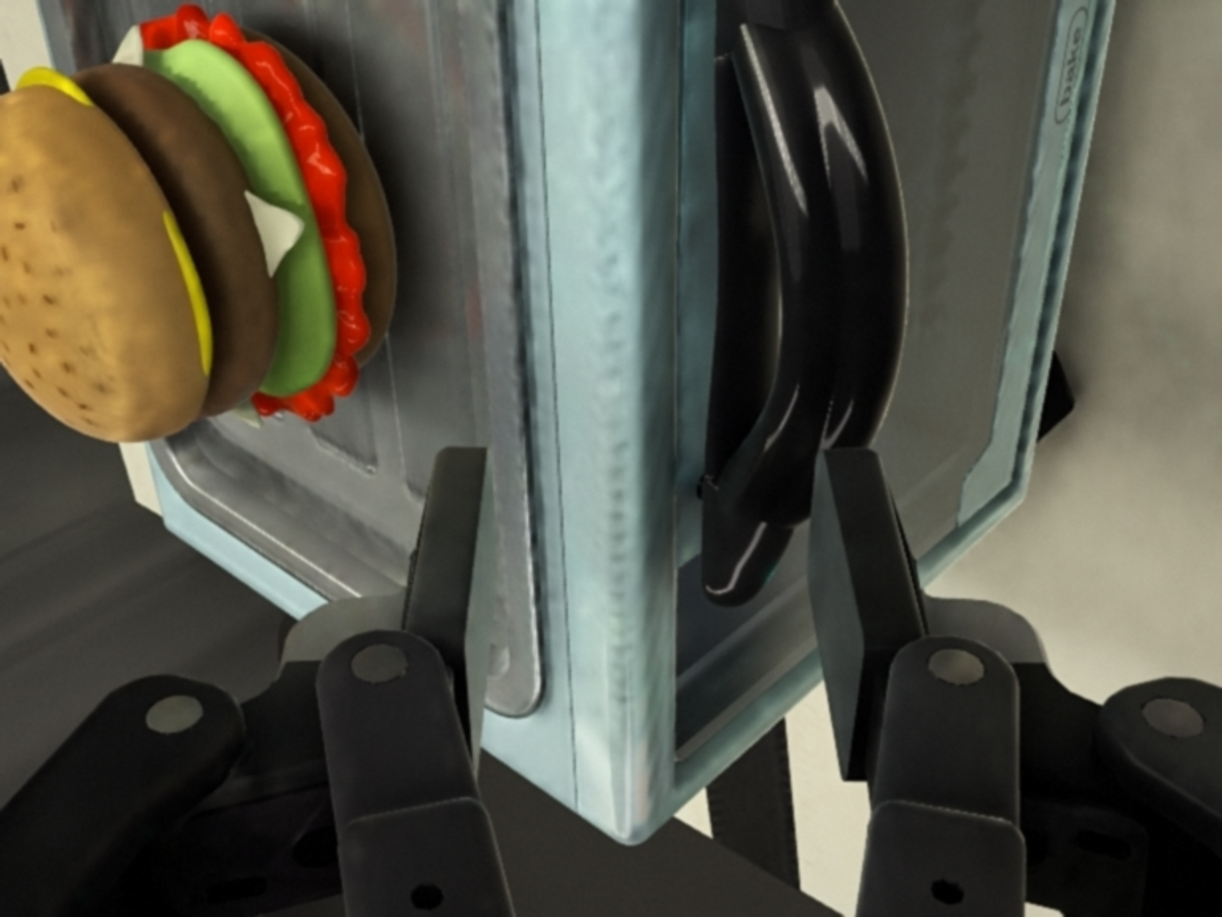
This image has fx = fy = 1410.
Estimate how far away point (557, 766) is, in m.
0.309
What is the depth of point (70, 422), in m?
0.256
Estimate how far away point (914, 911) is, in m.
0.104
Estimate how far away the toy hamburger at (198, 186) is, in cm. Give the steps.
Physical size ≈ 7.5 cm
Edge pixels: (198, 6), (198, 420)
Apparent size = 420 - 6 = 414 px
Distance from the camera = focal length · physical size / apparent size = 1410 · 7.5 / 414 = 25.5 cm
